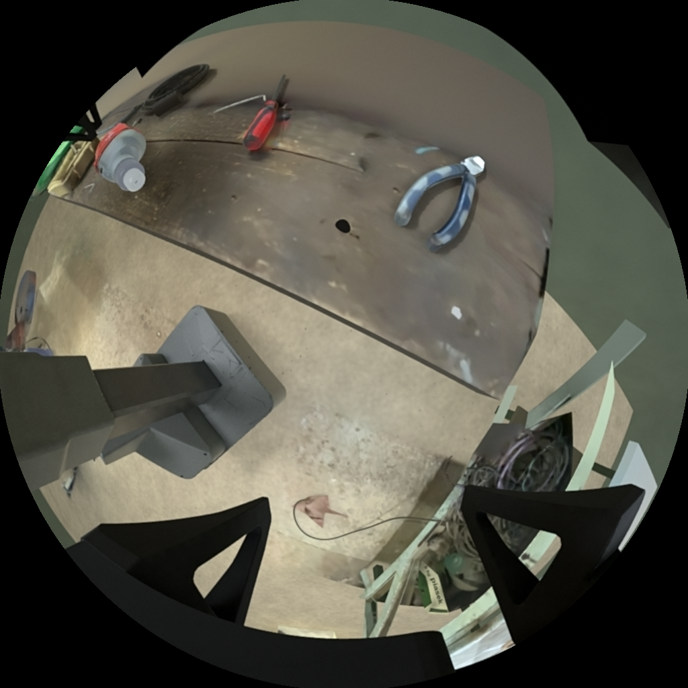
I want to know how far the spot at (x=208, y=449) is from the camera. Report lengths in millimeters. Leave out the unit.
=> 660
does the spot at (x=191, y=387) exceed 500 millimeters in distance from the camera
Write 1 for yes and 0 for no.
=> 1
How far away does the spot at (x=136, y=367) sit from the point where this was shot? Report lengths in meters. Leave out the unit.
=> 0.430
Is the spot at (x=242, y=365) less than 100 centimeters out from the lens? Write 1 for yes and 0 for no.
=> 1
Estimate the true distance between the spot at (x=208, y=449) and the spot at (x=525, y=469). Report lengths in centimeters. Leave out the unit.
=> 109.4
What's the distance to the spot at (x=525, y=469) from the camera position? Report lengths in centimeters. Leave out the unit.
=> 58.3
